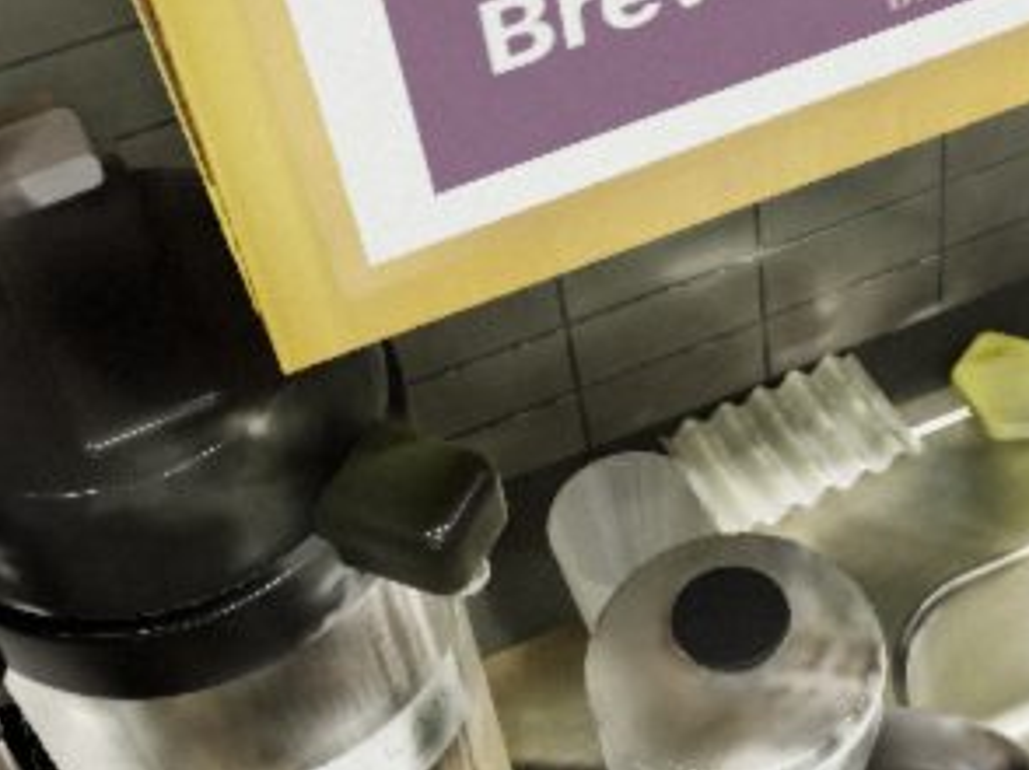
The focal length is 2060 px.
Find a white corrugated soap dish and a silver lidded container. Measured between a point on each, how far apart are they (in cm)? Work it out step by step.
White corrugated soap dish: at (803, 432), depth ≈ 102.2 cm
Silver lidded container: at (796, 687), depth ≈ 68.5 cm
Gap in the image plane ≈ 5.9 cm
Depth gap = 102.2 - 68.5 = 33.7 cm
Straight-line distance = sqrt(gap in the image plane^2 + depth gap^2) = sqrt(5.9^2 + 33.7^2) = 34.2 cm
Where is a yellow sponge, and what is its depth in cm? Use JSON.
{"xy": [999, 393], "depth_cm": 102.4}
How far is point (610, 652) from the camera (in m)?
0.701
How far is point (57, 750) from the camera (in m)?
0.655
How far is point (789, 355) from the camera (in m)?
1.047
